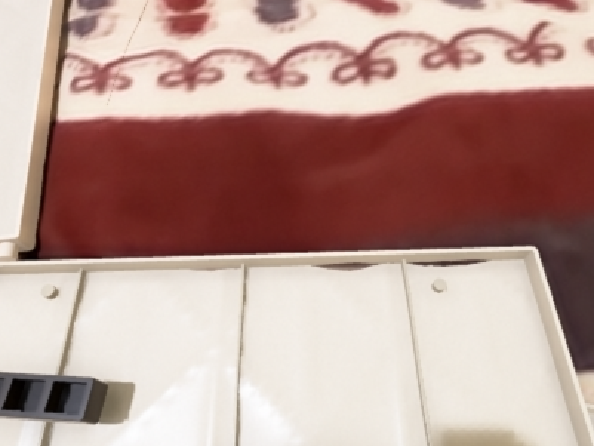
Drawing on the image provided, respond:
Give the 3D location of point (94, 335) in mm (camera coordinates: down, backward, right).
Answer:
(45, -169, -81)

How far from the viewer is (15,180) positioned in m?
0.191

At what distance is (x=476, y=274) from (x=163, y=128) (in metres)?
0.160

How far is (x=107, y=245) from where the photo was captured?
18.6 cm

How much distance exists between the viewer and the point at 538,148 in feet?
0.664

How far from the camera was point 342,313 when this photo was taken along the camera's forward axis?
0.555 ft

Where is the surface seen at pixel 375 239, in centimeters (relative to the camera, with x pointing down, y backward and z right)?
(0.8, -18.4, 3.5)

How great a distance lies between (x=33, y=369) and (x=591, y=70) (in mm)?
299

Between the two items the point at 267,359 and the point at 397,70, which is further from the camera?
the point at 397,70

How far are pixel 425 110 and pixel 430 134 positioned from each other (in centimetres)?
1.5

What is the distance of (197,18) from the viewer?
265 millimetres

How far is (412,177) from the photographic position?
0.198 m

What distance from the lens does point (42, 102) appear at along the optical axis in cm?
21.9

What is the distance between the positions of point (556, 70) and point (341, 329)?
0.181m

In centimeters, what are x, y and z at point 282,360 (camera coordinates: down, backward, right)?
(5.4, -16.1, -0.5)

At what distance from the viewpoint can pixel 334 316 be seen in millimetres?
169

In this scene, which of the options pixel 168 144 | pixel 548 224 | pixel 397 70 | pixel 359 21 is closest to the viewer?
pixel 548 224

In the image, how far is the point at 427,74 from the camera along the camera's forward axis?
226mm

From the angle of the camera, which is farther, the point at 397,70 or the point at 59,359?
the point at 397,70

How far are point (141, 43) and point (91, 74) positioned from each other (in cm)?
3.4

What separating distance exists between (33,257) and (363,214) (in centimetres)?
14.7

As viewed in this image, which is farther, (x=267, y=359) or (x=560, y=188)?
(x=560, y=188)

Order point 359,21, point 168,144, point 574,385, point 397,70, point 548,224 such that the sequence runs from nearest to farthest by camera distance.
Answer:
point 574,385, point 548,224, point 168,144, point 397,70, point 359,21
